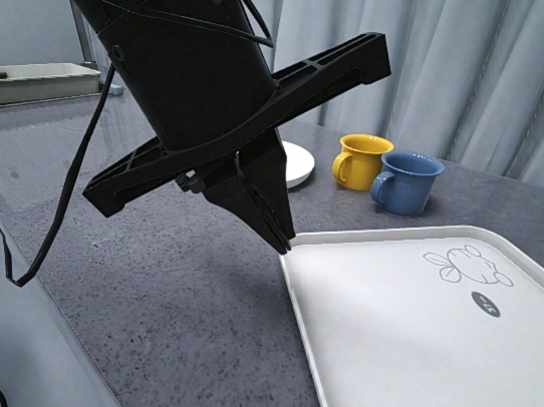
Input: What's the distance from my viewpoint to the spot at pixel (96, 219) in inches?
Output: ~14.5in
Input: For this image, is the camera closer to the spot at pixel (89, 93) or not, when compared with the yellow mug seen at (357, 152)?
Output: No
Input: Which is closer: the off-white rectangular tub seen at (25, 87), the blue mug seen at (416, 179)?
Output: The blue mug
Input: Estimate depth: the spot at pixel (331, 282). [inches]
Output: ~12.0in
